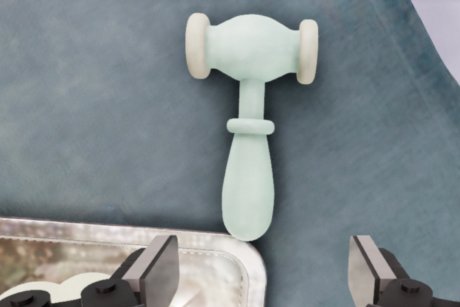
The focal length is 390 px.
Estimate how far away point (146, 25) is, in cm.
23.4
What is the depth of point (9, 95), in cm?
23.4
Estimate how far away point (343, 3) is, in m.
0.24
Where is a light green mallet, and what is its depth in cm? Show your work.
Pixel: (253, 64)
Endpoints: (247, 240), (252, 14)
Span in the image = √((252 − 247)² + (240 − 14)²) = 226 px
True span ≈ 11.9 cm
Depth = focal length × true span ÷ span in the image = 390 × 11.9 ÷ 226 = 20.5 cm
